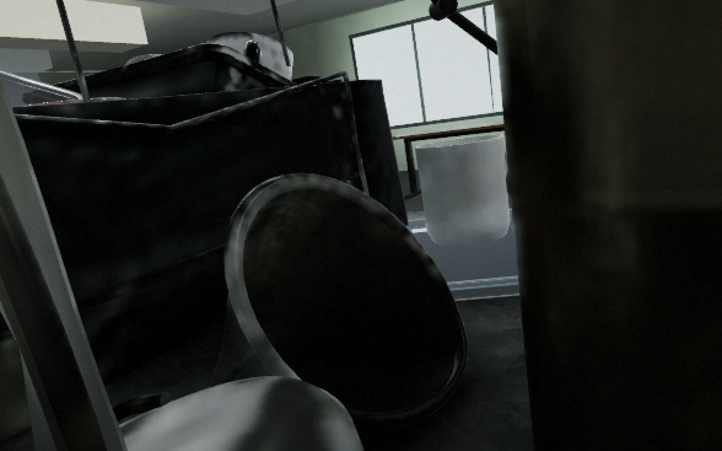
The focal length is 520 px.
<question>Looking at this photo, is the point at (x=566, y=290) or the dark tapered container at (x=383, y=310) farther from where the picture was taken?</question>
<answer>The dark tapered container at (x=383, y=310)</answer>
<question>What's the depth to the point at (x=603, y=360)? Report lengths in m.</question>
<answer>Roughly 0.111 m</answer>
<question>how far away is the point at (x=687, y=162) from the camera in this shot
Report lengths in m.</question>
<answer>Roughly 0.089 m</answer>
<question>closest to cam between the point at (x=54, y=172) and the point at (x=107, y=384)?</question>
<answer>The point at (x=54, y=172)</answer>
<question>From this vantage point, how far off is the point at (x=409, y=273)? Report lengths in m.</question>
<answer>Roughly 0.265 m</answer>
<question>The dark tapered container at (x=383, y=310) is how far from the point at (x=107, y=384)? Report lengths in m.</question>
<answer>Roughly 0.162 m</answer>
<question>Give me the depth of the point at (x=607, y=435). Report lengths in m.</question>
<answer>Roughly 0.114 m</answer>
